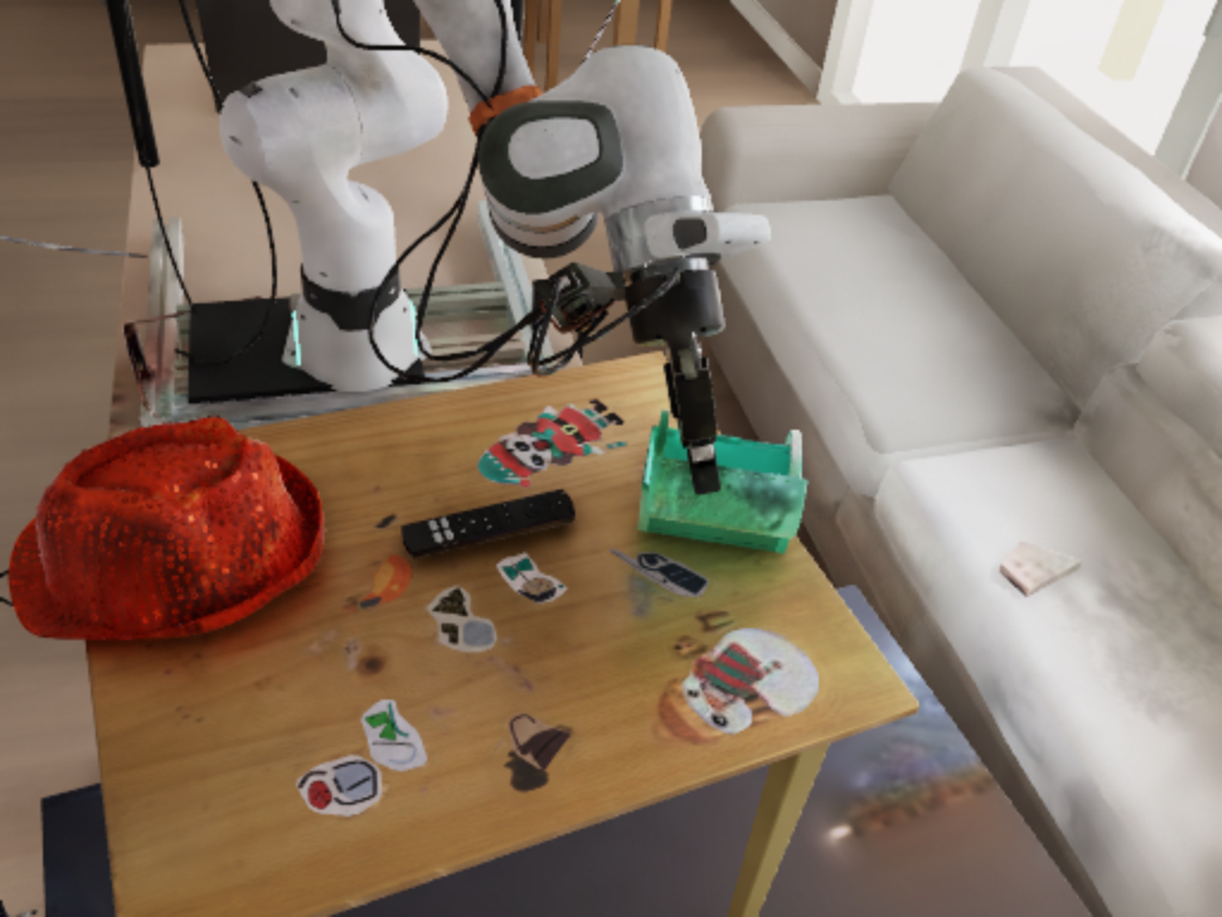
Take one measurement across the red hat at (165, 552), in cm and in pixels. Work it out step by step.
Actual size ≈ 17.4 cm
Edges: (146, 427), (179, 637)
Apparent size = √((179 - 146)² + (637 - 427)²) = 213 px
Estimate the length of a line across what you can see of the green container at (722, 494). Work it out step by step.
Actual size ≈ 9.9 cm
Edges: (715, 541), (731, 437)
Apparent size = √((731 - 715)² + (541 - 437)²) = 105 px
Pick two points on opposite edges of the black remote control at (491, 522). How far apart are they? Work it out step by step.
Actual size ≈ 15.4 cm
Edges: (403, 542), (572, 504)
Apparent size = √((572 - 403)² + (542 - 504)²) = 173 px
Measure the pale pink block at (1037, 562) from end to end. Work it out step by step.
Actual size ≈ 8.2 cm
Edges: (1019, 544), (1057, 582)
Apparent size = √((1057 - 1019)² + (582 - 544)²) = 54 px
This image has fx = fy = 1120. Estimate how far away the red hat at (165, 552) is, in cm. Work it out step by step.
Distance from the camera = focal length × actual size / apparent size = 1120 × 17.4 / 213 = 91.5 cm
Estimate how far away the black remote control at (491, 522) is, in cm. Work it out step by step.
Distance from the camera = focal length × actual size / apparent size = 1120 × 15.4 / 173 = 99.7 cm
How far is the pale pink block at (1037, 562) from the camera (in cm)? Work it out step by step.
Distance from the camera = focal length × actual size / apparent size = 1120 × 8.2 / 54 = 170.1 cm
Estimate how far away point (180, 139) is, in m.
1.918
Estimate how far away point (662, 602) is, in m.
0.964
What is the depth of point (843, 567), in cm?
219.1
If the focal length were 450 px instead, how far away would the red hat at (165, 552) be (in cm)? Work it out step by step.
Distance from the camera = focal length × actual size / apparent size = 450 × 17.4 / 213 = 36.8 cm
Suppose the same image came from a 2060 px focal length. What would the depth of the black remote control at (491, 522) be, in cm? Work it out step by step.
Distance from the camera = focal length × actual size / apparent size = 2060 × 15.4 / 173 = 183.4 cm
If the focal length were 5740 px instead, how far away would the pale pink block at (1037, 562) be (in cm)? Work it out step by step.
Distance from the camera = focal length × actual size / apparent size = 5740 × 8.2 / 54 = 871.6 cm
